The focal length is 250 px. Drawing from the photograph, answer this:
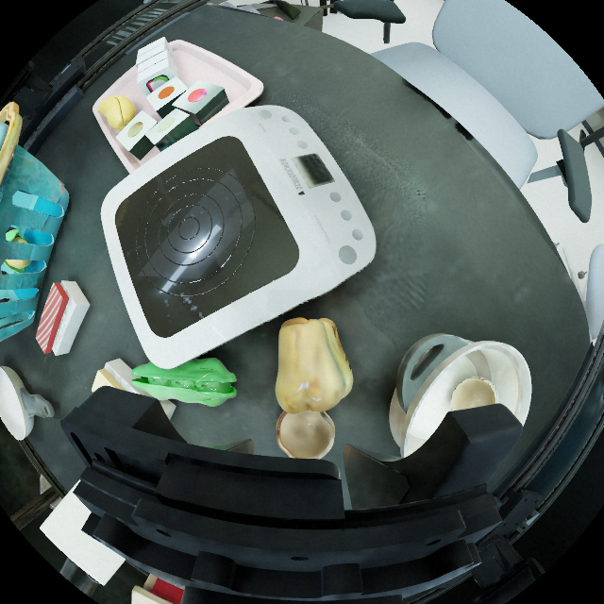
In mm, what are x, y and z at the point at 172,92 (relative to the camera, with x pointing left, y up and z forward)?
(124, 200, 157)

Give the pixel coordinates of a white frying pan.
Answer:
(41,405)

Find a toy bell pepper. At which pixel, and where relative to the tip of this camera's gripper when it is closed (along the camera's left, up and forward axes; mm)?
(310, 387), offset (-6, 45, -7)

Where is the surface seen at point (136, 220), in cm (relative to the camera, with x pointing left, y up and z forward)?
(12.1, 5.9, 14.8)

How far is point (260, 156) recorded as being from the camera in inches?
5.79

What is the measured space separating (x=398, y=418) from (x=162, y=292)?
180 millimetres

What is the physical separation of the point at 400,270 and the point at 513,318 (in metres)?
0.133

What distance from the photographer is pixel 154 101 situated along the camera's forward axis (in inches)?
6.20

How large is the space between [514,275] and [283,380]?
22.9cm

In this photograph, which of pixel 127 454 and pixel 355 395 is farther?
pixel 355 395

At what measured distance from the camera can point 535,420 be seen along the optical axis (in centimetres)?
17.9

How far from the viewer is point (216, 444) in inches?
7.21

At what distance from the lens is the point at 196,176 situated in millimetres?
147

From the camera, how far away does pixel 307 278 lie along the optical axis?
14.7 cm

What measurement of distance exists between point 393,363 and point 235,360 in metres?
0.121

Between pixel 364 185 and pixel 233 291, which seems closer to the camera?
pixel 233 291

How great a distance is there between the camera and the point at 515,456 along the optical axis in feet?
0.589

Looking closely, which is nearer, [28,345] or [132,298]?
[132,298]

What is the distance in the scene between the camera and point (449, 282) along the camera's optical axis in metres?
0.180

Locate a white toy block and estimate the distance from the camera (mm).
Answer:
[150, 80], 147 mm
